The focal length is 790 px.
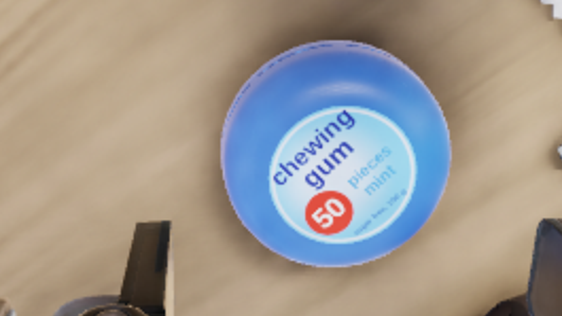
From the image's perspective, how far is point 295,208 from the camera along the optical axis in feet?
0.60

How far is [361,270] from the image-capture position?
8.45 inches

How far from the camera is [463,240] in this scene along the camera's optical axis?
0.703 ft

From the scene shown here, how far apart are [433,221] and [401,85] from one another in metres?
0.05

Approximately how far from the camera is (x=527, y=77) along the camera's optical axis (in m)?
0.20

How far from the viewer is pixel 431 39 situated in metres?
0.20

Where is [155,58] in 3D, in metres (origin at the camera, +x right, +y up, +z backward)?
(-0.030, 0.024, -0.190)

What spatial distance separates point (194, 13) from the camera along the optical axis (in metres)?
0.19

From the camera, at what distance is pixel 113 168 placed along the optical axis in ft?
0.65

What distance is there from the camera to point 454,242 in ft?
0.70

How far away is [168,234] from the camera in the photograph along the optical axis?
0.15 meters

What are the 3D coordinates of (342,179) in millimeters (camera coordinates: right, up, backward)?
(14, -5, -182)

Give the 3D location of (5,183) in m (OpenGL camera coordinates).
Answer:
(-0.071, -0.006, -0.197)
